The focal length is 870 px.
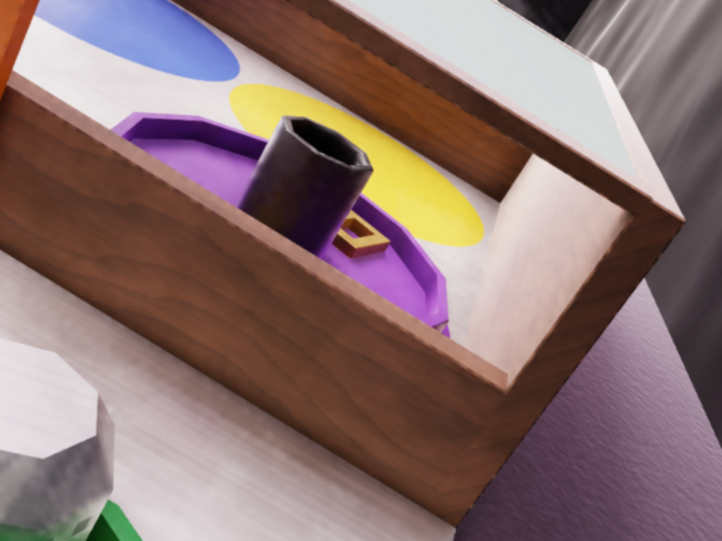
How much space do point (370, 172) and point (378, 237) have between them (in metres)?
0.029

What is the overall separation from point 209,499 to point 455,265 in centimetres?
12.6

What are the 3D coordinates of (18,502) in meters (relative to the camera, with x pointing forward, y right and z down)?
(0.065, -0.025, 0.017)

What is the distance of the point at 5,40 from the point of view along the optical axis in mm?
114

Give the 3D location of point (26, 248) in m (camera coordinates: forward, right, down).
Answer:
(0.129, -0.049, -0.003)

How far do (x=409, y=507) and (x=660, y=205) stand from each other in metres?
0.056

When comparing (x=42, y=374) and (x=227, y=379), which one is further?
(x=227, y=379)

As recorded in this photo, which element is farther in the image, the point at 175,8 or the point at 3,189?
the point at 175,8

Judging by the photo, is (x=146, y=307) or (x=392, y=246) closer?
(x=146, y=307)

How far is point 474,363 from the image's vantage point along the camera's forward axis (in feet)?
0.403

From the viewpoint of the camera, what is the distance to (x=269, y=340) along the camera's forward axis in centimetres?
12.6

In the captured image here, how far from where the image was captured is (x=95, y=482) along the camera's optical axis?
0.071 meters

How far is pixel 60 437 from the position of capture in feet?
0.226

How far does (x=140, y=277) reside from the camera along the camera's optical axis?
0.127 metres

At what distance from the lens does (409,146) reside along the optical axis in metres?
0.300

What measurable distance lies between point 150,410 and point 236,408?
1.4 cm

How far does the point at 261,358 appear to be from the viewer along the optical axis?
12.7cm

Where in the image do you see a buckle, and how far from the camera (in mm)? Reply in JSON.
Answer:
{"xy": [349, 249], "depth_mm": 184}
